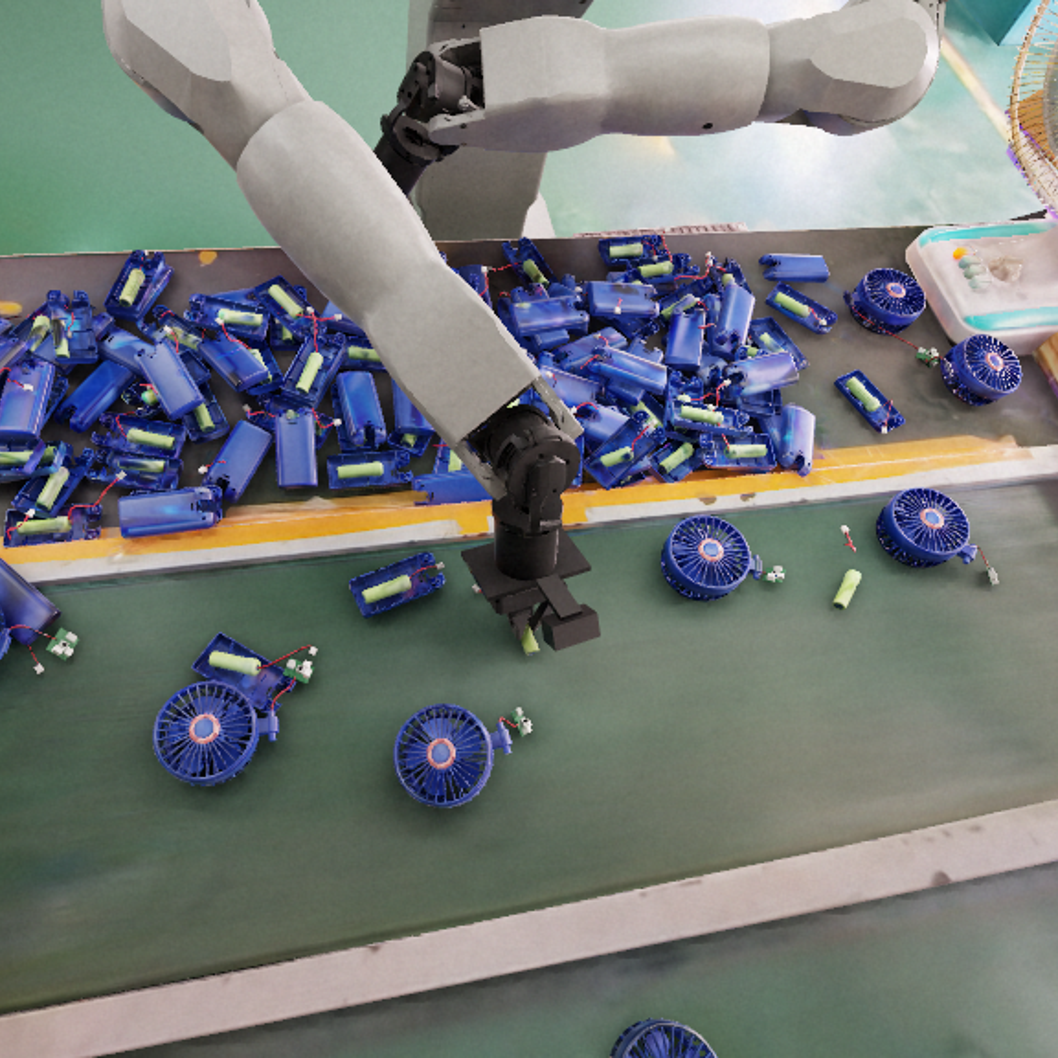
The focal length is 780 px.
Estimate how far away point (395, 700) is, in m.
0.74
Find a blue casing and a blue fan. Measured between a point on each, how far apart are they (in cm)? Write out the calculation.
Blue casing: pixel (283, 296), depth ≈ 92.0 cm
Blue fan: pixel (217, 739), depth ≈ 68.2 cm
Offset in the image plane ≈ 45.9 cm
Depth offset = 92.0 - 68.2 = 23.8 cm
Total distance = √(offset in the image plane² + depth offset²) = √(45.9² + 23.8²) = 51.7 cm
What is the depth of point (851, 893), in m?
0.70
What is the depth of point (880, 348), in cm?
103.7
